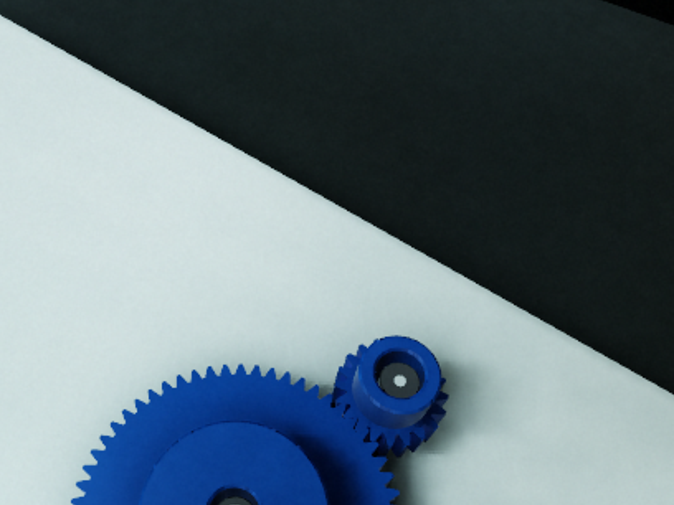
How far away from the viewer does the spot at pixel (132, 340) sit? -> 6.2 inches
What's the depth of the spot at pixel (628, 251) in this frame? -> 7.4 inches
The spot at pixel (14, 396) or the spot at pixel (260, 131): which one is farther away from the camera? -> the spot at pixel (260, 131)
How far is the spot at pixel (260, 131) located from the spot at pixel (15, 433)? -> 3.9 inches
